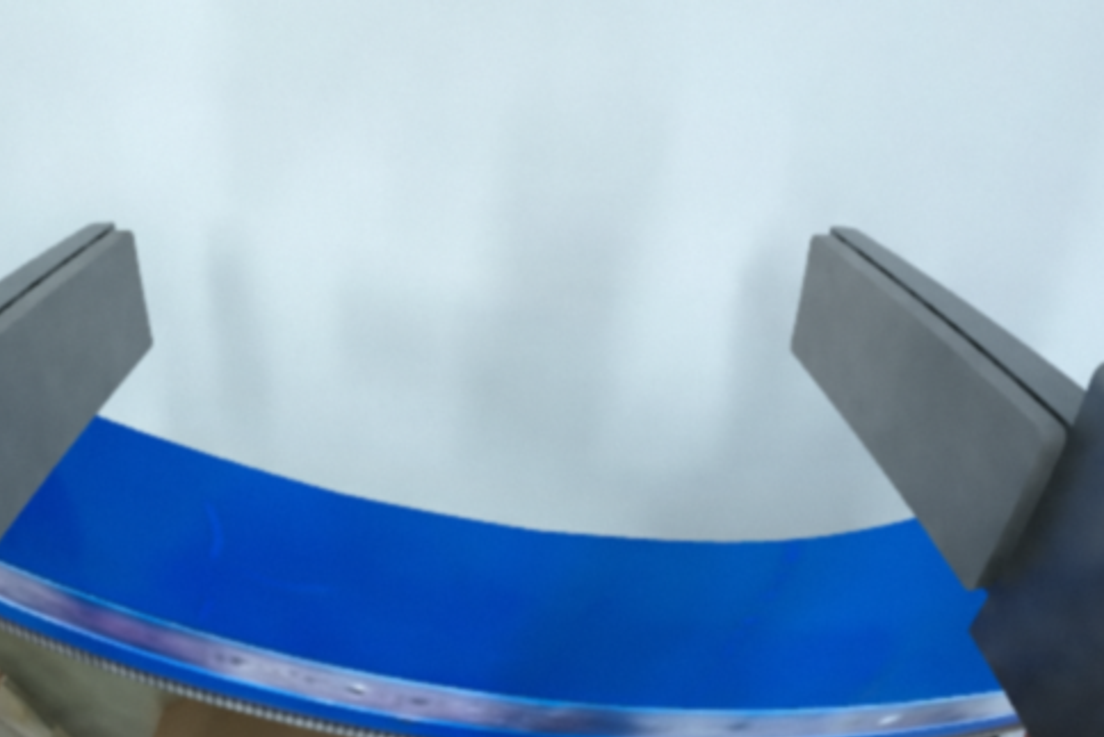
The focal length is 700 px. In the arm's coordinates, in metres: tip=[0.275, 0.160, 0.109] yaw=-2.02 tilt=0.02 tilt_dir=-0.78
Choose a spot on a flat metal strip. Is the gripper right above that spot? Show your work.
Flat metal strip: pixel (537, 724)
Spot straight below the gripper: (470, 219)
Offset right in the image ≈ 0.041 m
Offset up in the image ≈ -0.321 m
Image right, in the arm's axes = (cos(yaw), sin(yaw)) = (cos(-2.02), sin(-2.02)) = (-0.434, -0.901)
Image up, in the arm's axes = (-sin(yaw), cos(yaw)) = (0.901, -0.434)
Move = offset right * image right + offset up * image up = 0.041 * (-0.434, -0.901) + (-0.321) * (0.901, -0.434) = (-0.307, 0.102) m
Goal = tip + move = (0.275, 0.160) + (-0.307, 0.102) = (-0.032, 0.262) m
Distance to move = sqrt((-0.307)^2 + 0.102^2) = 0.324 m
Lined up (within 0.02 m)? 0.324 >= 0.02, so no
